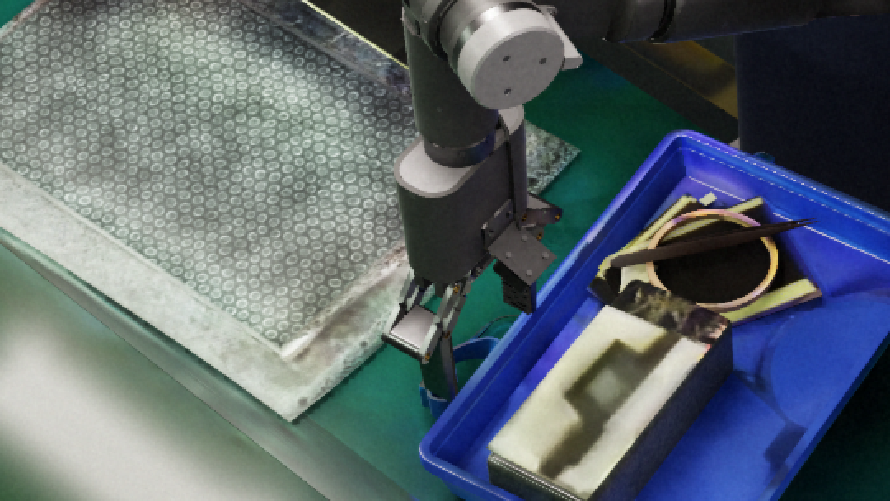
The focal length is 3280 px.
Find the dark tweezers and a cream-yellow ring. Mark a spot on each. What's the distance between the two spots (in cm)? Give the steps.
Dark tweezers: pixel (727, 239), depth ~ 212.0 cm
Cream-yellow ring: pixel (701, 216), depth ~ 214.7 cm
Difference in the image plane ~ 2.1 cm
Depth difference = 214.7 - 212.0 = 2.7 cm
Distance = sqrt(difference in the image plane**2 + depth difference**2) = sqrt(2.1**2 + 2.7**2) = 3.4 cm
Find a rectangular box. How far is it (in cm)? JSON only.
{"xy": [630, 360], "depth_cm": 202.5}
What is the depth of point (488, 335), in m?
2.139
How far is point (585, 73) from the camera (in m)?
2.282
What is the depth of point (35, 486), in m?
2.094
